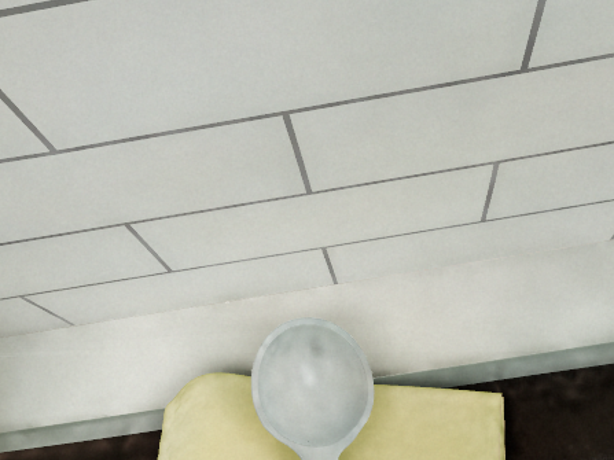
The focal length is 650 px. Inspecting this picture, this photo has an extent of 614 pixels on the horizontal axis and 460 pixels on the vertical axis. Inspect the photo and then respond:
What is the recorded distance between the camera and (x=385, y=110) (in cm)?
14.0

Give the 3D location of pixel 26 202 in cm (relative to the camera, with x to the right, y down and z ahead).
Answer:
(-6.7, -0.6, 15.7)

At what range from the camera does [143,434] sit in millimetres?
218

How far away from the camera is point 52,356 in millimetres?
238

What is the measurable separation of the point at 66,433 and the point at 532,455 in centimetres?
15.3

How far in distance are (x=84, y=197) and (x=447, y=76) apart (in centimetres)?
8.9

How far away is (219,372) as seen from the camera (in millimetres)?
223

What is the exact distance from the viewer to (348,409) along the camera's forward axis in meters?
0.201

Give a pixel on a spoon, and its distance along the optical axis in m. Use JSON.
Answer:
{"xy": [297, 404], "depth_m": 0.203}

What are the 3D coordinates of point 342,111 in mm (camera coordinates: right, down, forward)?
(8, -25, 139)

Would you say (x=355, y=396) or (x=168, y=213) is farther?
(x=355, y=396)

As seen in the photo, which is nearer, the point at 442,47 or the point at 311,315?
the point at 442,47

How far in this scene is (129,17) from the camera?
0.353 ft

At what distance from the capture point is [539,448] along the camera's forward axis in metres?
0.200

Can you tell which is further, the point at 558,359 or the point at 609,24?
the point at 558,359

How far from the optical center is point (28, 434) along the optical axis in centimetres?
22.3

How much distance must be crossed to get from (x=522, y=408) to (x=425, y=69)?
0.126 metres
